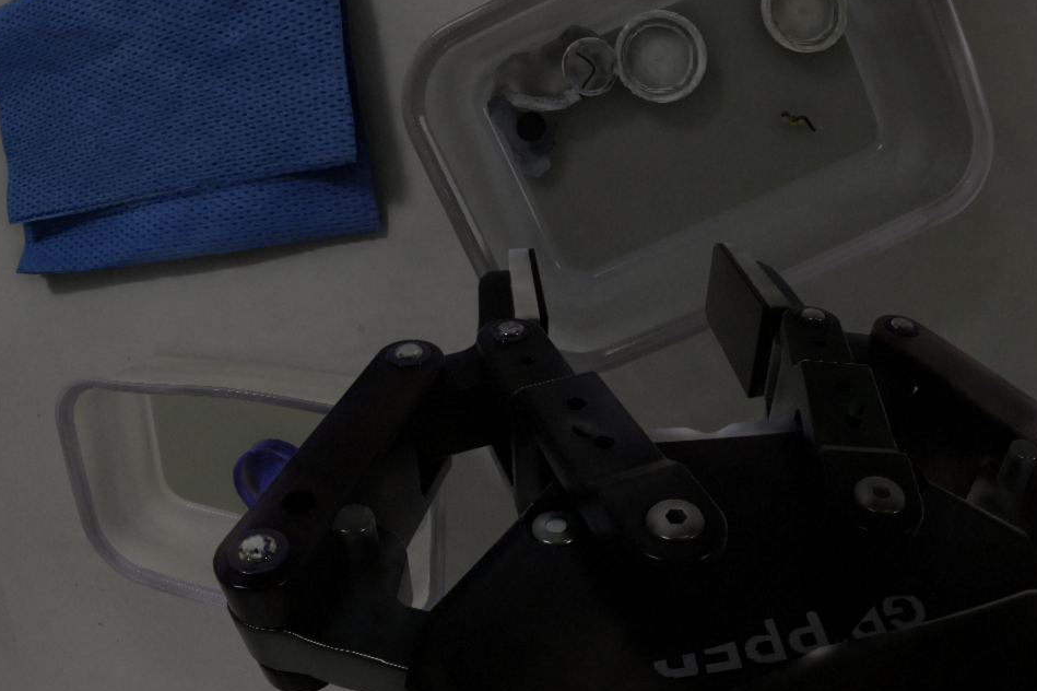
Input: With the gripper opened to 0.77 inches, will the round cap located at (647, 58) fit between the fingers?
Output: no
Input: I'd like the distance from the camera to the round cap located at (647, 58). A rough figure will do. Say it as you would aloud.
Output: nine inches
